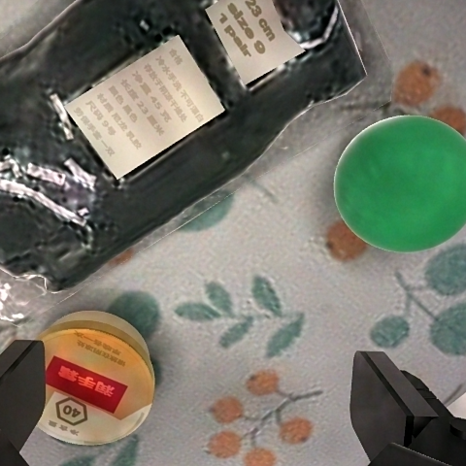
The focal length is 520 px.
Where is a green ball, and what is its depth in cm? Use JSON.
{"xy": [420, 168], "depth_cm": 20.5}
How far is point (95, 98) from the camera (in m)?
0.231
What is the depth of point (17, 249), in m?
0.257
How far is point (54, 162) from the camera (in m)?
0.244
